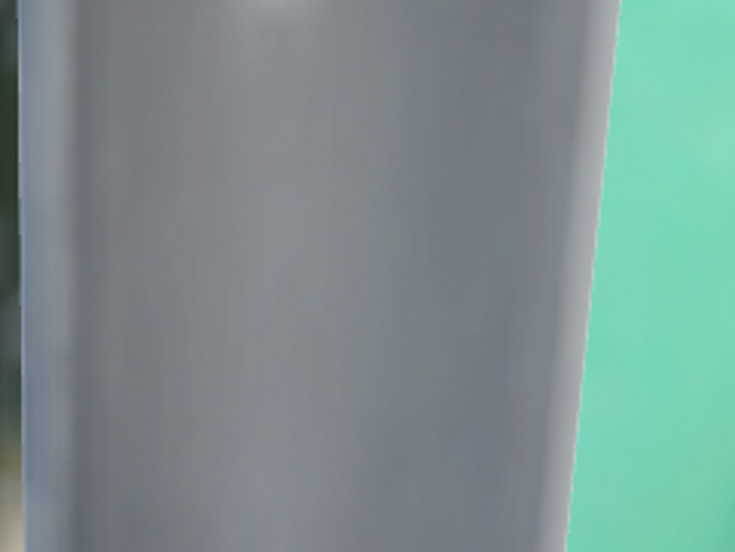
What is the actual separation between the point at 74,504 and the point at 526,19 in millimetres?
29

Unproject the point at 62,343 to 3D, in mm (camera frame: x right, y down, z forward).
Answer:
(-13, 3, 55)

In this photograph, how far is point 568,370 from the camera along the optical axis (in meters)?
0.058

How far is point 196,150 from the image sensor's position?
53 millimetres

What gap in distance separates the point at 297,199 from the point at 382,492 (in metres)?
0.014

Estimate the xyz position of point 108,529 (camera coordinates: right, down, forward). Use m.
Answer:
(-0.012, 0.011, 0.057)

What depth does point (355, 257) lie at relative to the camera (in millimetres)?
55

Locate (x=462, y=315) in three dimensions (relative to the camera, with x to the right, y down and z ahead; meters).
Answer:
(0.004, 0.002, 0.056)

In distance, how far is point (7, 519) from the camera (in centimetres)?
22.8

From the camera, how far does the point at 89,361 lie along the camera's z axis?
0.181 ft

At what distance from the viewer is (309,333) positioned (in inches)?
2.20

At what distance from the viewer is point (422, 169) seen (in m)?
0.054

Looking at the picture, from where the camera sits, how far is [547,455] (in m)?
0.059

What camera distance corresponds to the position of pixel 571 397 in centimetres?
5.8

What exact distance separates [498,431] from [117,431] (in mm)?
17
